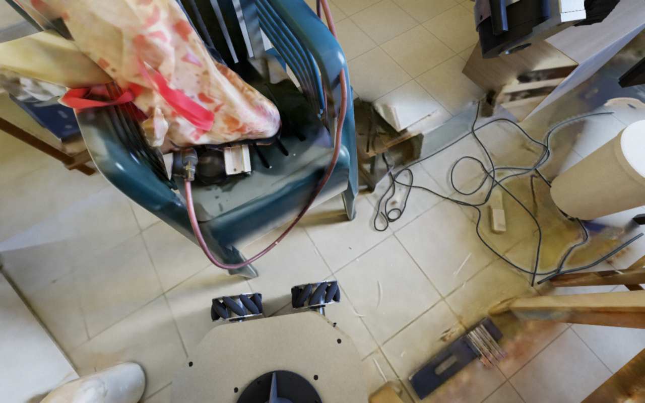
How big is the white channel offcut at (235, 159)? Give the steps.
Physical span ≈ 6.3 cm
Edges: (224, 161), (249, 157)
Span in pixels = √((249 - 224)² + (161 - 157)²) = 25 px
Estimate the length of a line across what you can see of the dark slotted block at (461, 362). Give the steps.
Physical span ≈ 39.0 cm
Edges: (418, 396), (501, 332)
Span in pixels = √((501 - 418)² + (396 - 332)²) = 105 px
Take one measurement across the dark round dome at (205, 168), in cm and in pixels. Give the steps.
Physical span ≈ 7.8 cm
Edges: (204, 182), (207, 151)
Span in pixels = √((207 - 204)² + (182 - 151)²) = 31 px
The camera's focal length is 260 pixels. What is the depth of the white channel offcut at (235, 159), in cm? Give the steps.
Distance = focal length × physical span / span in pixels = 260 × 6.3 / 25 = 65.5 cm
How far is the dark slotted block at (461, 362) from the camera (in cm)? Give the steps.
Distance = focal length × physical span / span in pixels = 260 × 39.0 / 105 = 96.6 cm
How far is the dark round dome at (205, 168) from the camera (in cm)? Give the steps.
Distance = focal length × physical span / span in pixels = 260 × 7.8 / 31 = 65.4 cm
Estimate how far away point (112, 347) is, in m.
1.061
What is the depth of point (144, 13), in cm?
39.8
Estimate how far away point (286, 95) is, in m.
0.743
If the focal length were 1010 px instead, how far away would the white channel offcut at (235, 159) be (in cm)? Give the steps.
Distance = focal length × physical span / span in pixels = 1010 × 6.3 / 25 = 254.5 cm
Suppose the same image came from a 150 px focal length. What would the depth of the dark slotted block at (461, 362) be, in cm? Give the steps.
Distance = focal length × physical span / span in pixels = 150 × 39.0 / 105 = 55.7 cm
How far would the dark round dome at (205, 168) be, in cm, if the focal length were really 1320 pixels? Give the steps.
Distance = focal length × physical span / span in pixels = 1320 × 7.8 / 31 = 332.1 cm
